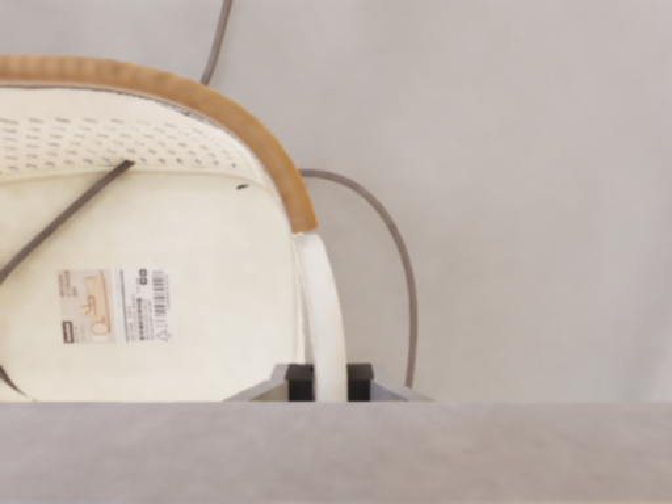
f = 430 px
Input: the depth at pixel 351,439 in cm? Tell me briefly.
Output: I'd estimate 9.2 cm.
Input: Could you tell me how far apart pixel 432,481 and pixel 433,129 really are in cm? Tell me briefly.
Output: Around 25.4 cm, point to point.
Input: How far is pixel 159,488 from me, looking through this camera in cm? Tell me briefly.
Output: It's roughly 7.7 cm from the lens.
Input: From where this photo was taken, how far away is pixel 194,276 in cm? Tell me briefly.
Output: Roughly 29.6 cm from the viewpoint.
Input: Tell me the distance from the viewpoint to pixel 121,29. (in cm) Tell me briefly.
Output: The camera is 28.9 cm from pixel 121,29.
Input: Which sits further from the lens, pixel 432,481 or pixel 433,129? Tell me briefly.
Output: Looks like pixel 433,129.
